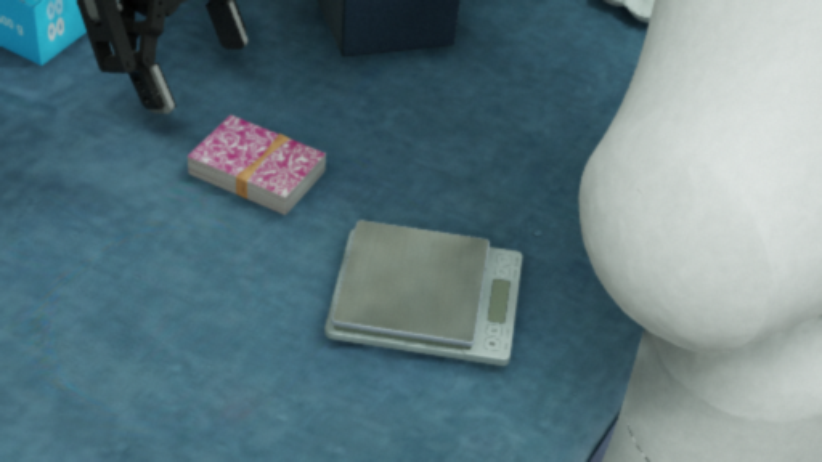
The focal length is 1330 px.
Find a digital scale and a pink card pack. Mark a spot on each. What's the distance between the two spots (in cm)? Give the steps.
Digital scale: pixel (439, 286), depth ~ 92.2 cm
Pink card pack: pixel (288, 164), depth ~ 100.4 cm
Offset across the image ~ 14.3 cm
Depth offset = 100.4 - 92.2 = 8.2 cm
Straight-line distance = sqrt(offset across the image**2 + depth offset**2) = sqrt(14.3**2 + 8.2**2) = 16.5 cm
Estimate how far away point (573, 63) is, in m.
1.15
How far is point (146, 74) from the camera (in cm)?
93.0
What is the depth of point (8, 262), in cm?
93.8
